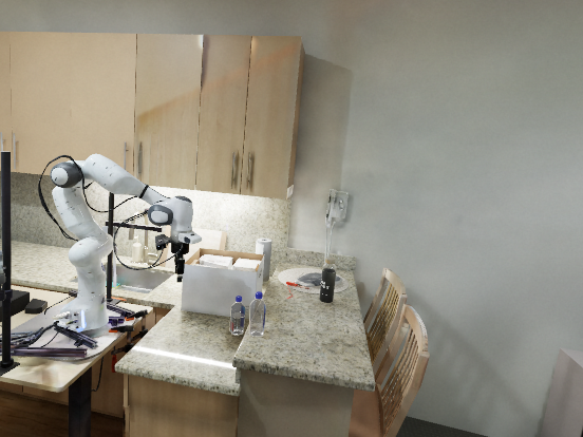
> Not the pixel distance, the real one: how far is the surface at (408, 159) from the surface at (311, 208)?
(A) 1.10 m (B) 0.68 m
(B)
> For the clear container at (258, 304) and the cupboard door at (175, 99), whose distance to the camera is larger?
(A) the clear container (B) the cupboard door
(B)
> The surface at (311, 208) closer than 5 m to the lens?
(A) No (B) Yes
(B)
